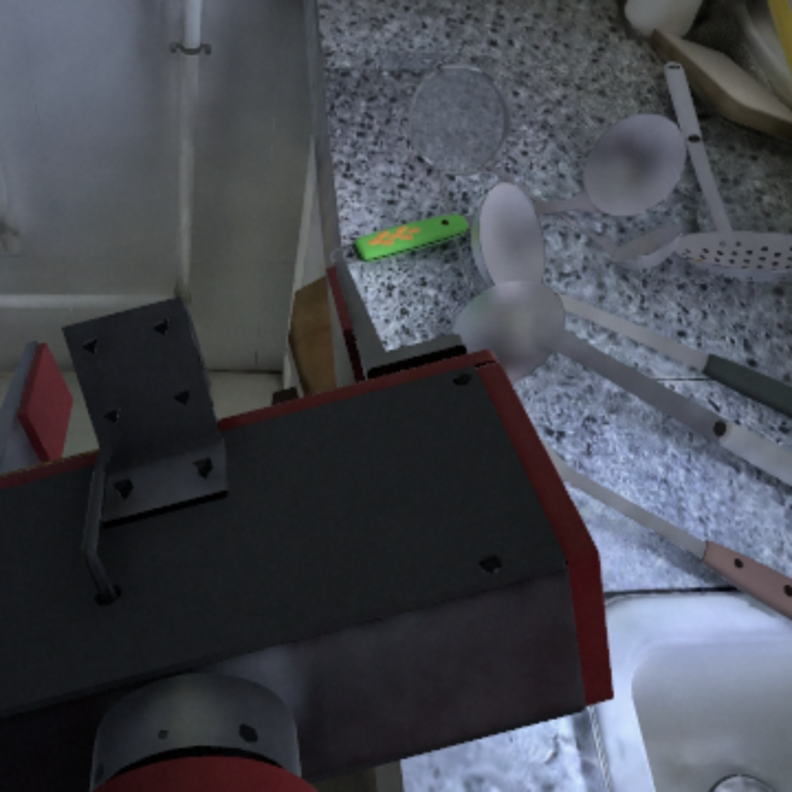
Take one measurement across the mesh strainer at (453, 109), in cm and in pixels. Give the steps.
Actual size ≈ 9.6 cm
Opposite edges: (434, 70), (483, 169)
Size in pixels = √((483 - 434)² + (169 - 70)²) = 110 px
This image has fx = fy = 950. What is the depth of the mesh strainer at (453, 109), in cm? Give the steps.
Distance from the camera = focal length · actual size / size in pixels = 950 · 9.6 / 110 = 82.9 cm
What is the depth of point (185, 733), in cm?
15.9
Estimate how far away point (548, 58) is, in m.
0.98
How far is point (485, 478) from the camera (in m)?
0.19
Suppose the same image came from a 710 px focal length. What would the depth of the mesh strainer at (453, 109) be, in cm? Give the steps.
Distance from the camera = focal length · actual size / size in pixels = 710 · 9.6 / 110 = 62.0 cm
